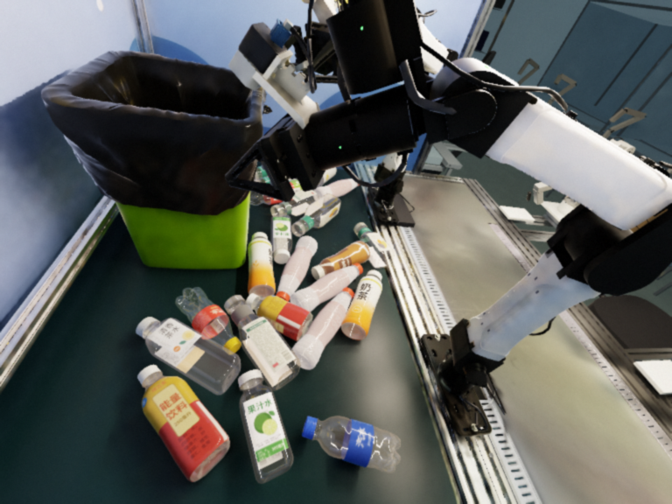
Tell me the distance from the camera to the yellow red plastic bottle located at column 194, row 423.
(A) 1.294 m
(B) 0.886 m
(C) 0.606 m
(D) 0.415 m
D
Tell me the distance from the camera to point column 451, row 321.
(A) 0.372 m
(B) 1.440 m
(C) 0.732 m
C
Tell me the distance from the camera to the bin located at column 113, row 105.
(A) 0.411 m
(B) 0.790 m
A
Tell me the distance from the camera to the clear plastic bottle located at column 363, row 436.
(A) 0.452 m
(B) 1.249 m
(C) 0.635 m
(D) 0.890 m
A
